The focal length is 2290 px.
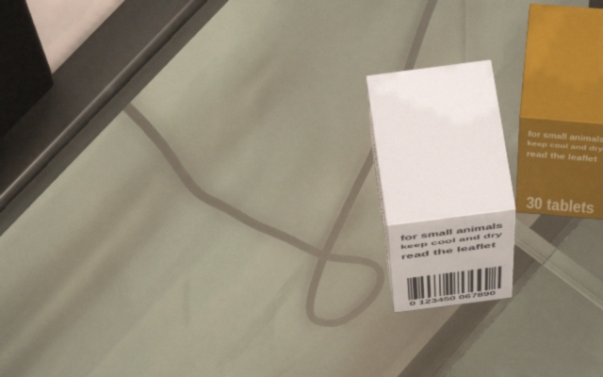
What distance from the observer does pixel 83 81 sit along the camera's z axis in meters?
1.210

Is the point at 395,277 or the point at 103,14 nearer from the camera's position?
the point at 395,277

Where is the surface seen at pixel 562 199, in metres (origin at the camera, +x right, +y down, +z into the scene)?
(0.131, 0.005, 1.152)

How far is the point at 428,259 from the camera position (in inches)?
43.19

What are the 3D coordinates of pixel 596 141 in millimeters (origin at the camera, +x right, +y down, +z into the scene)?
(140, -22, 1088)

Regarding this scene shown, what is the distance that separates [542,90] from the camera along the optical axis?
1079 millimetres

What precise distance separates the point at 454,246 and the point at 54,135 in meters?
0.238

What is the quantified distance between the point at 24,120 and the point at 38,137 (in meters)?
0.013

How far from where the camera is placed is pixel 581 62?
1084mm

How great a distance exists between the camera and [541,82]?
108.1 cm

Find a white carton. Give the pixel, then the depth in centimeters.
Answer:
[421,120], 107.7 centimeters

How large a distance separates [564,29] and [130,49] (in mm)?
249

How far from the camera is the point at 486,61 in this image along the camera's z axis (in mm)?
1087

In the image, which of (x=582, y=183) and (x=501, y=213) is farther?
(x=582, y=183)

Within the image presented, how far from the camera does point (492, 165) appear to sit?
106.5 cm

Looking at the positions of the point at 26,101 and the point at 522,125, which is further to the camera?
the point at 26,101

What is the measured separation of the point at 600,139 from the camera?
1085mm
